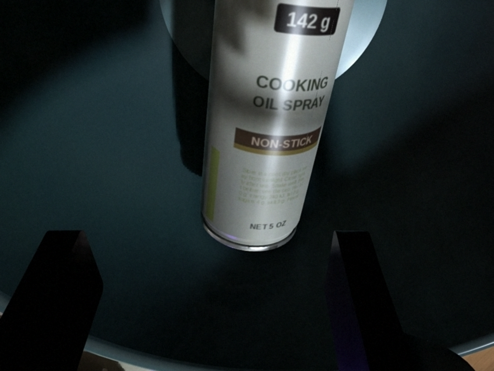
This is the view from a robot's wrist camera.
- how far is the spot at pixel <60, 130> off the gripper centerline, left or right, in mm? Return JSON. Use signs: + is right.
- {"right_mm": -83}
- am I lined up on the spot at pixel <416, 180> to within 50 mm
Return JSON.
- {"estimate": false}
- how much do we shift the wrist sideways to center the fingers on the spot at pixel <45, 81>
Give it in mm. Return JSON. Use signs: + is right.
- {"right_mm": -87}
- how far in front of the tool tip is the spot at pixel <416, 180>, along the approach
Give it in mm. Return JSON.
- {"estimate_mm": 104}
